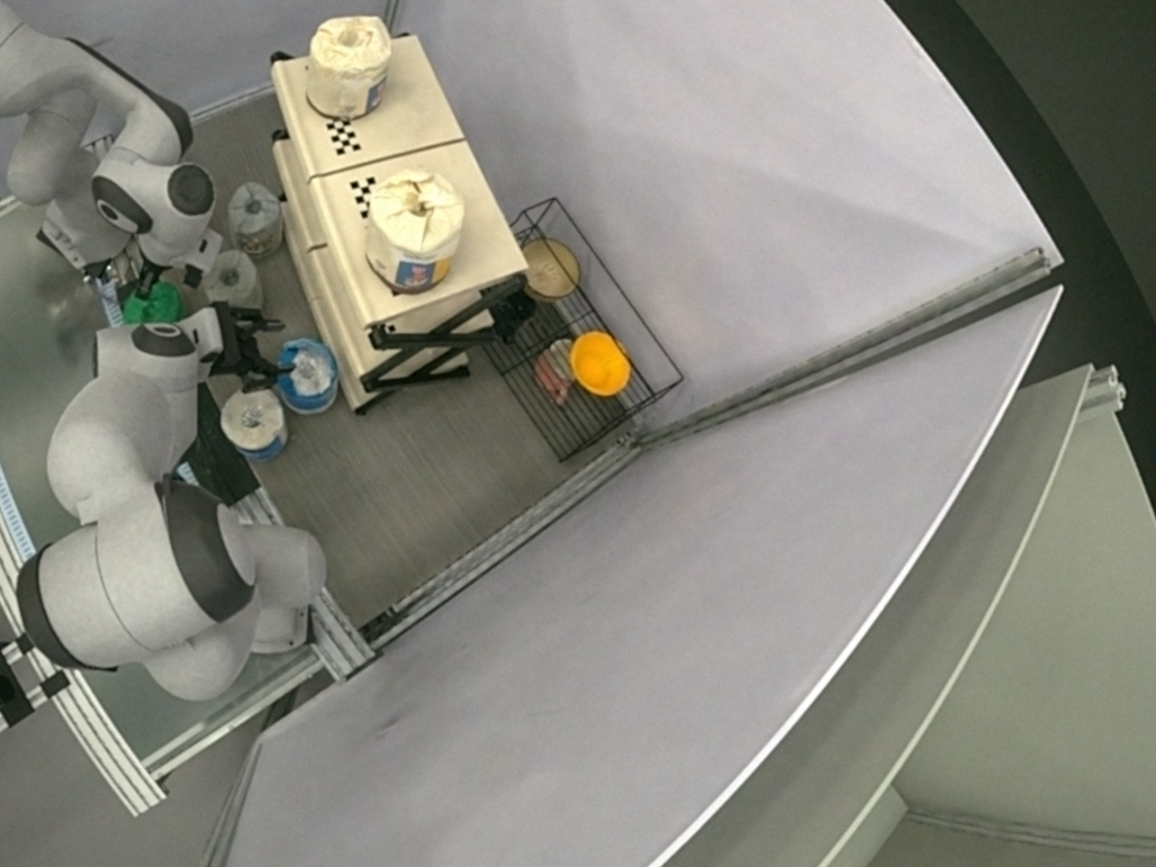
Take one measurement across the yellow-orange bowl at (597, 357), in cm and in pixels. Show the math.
True size ≈ 12.2 cm
Edges: (579, 337), (617, 391)
Size in pixels = √((617 - 579)² + (391 - 337)²) = 66 px
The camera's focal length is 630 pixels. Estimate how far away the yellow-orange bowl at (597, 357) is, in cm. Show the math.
Distance = focal length × true size / size in pixels = 630 × 12.2 / 66 = 116.5 cm
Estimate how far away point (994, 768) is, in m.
1.05
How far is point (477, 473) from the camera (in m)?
1.17
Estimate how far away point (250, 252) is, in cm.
105.5
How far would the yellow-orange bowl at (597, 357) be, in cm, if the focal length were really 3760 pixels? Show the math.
Distance = focal length × true size / size in pixels = 3760 × 12.2 / 66 = 695.0 cm
